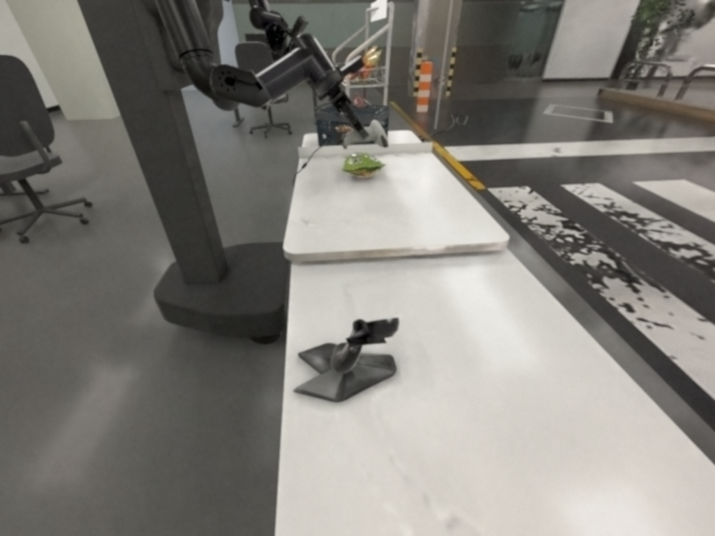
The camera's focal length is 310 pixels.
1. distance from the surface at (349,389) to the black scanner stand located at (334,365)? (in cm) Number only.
5.4
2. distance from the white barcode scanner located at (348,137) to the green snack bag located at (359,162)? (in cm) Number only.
9.3
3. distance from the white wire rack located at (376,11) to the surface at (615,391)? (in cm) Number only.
253.1
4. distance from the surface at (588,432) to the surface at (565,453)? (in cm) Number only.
5.7
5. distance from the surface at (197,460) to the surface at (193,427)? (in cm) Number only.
13.2
